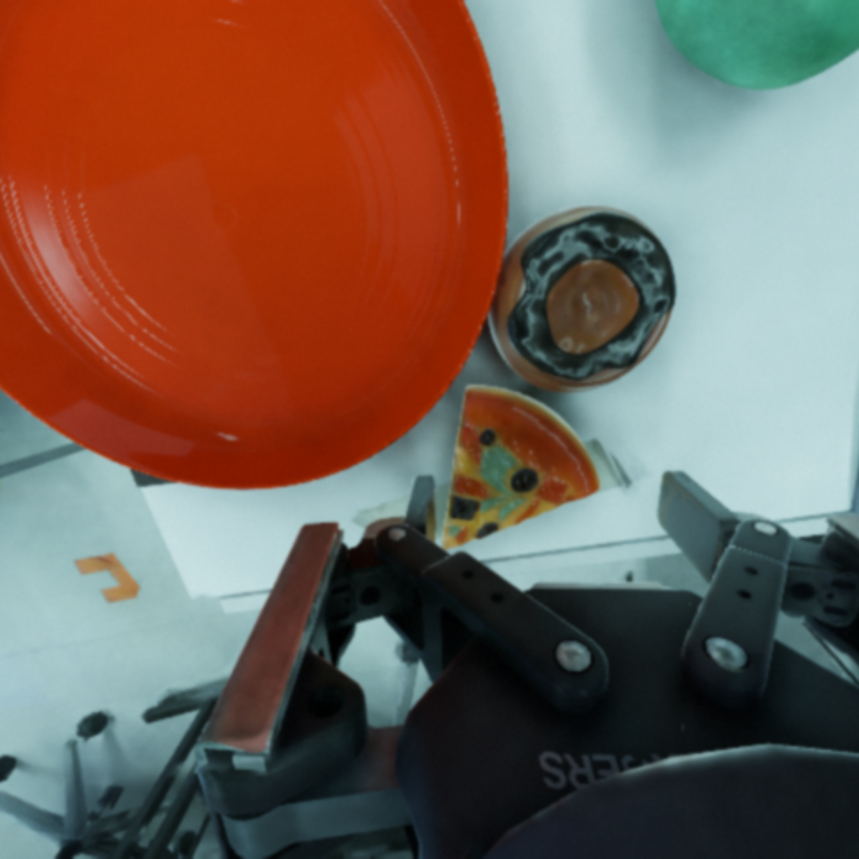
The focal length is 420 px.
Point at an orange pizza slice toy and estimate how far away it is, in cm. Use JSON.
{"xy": [498, 491], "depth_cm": 15.9}
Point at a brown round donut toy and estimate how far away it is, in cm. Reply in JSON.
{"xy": [596, 317], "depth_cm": 13.5}
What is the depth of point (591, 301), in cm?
13.4
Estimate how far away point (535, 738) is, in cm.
6.3
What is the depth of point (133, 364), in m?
0.154
